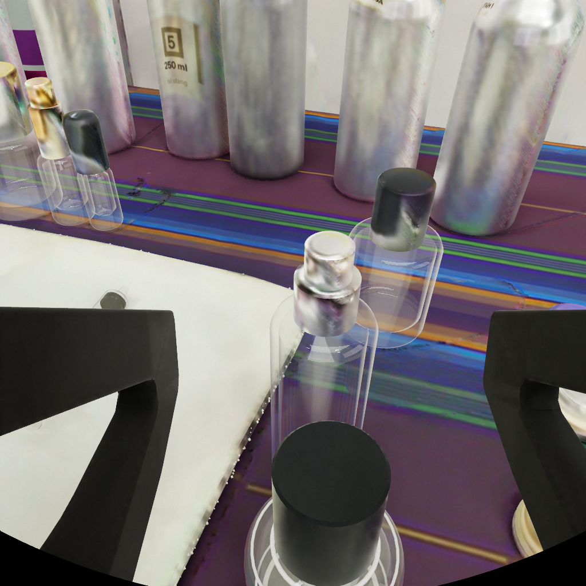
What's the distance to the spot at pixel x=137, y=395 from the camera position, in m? I'd estimate 0.081 m.
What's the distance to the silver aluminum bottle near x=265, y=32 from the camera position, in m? I'd estimate 0.317 m.
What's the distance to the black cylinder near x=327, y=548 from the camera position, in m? I'd estimate 0.123 m.
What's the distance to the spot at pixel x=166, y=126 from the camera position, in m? I'd estimate 0.399 m.
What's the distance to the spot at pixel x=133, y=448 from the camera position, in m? I'd estimate 0.075 m.
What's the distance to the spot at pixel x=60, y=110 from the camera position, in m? I'd estimate 0.297 m.
